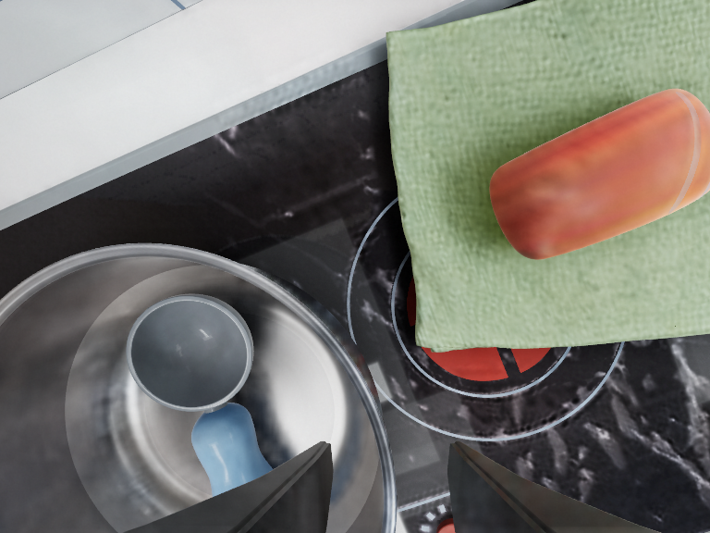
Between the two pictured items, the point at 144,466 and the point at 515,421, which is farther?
the point at 144,466

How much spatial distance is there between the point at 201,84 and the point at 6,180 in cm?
8.1

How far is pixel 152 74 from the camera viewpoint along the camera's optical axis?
0.524 feet

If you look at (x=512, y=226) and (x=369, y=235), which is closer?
(x=512, y=226)

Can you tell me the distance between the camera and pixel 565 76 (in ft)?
0.412

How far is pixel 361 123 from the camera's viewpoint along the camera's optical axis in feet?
0.478

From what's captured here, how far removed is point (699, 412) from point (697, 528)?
0.040 meters

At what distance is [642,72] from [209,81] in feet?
0.446

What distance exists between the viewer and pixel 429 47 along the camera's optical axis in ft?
0.435

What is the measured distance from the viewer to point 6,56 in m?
0.150

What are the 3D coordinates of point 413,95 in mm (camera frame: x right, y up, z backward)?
(18, 52, -135)

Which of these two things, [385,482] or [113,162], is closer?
[385,482]

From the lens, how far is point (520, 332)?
13.5 cm

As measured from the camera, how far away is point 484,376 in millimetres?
147

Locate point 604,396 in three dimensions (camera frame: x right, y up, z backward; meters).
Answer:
(0.082, -0.043, -0.141)

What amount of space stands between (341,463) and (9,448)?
9.8cm

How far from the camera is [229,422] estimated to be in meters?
0.139
